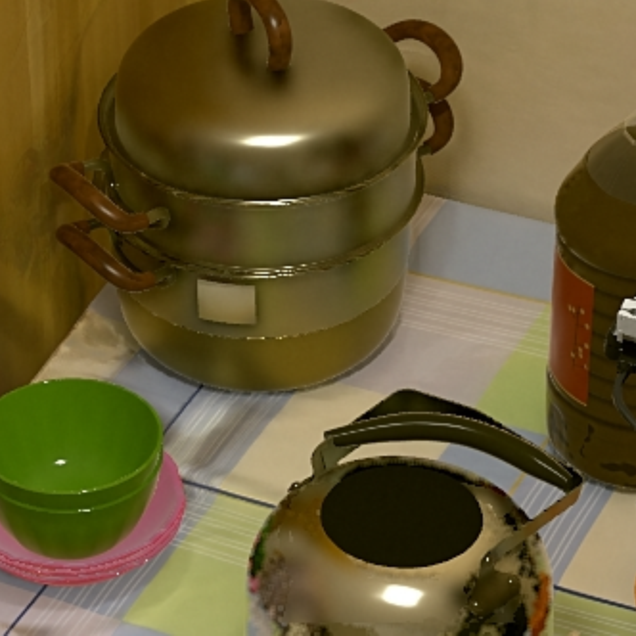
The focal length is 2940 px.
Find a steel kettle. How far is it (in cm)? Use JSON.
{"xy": [345, 567], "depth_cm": 205.1}
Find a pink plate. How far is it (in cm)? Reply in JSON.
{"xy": [64, 579], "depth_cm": 227.0}
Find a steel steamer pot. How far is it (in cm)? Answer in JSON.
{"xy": [280, 307], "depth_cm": 245.4}
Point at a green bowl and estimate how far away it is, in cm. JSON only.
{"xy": [54, 435], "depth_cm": 238.4}
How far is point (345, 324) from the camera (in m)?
2.493
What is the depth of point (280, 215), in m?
2.399
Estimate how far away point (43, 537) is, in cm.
228.0
